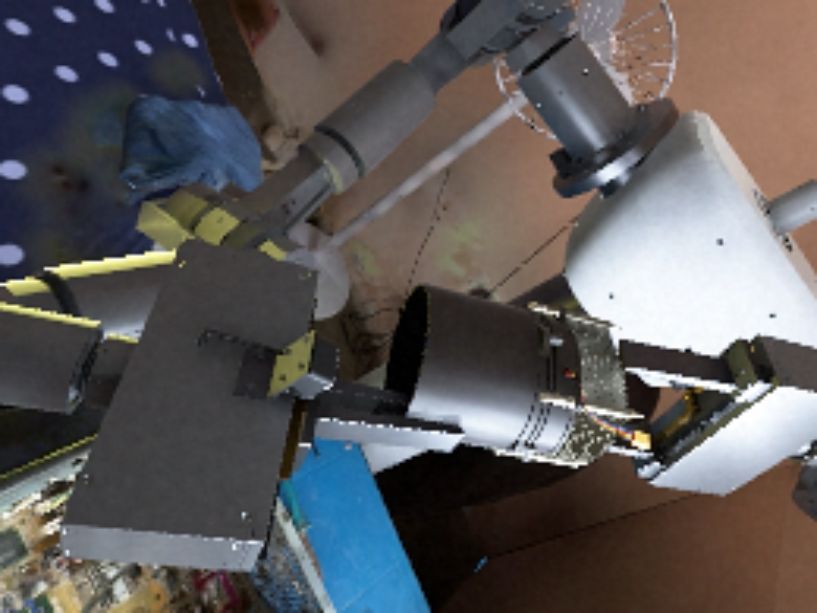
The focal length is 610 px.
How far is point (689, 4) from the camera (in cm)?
156.3
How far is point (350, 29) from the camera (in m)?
2.11
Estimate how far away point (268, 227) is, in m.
0.56
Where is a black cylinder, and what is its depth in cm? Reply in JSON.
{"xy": [435, 341], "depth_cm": 36.4}
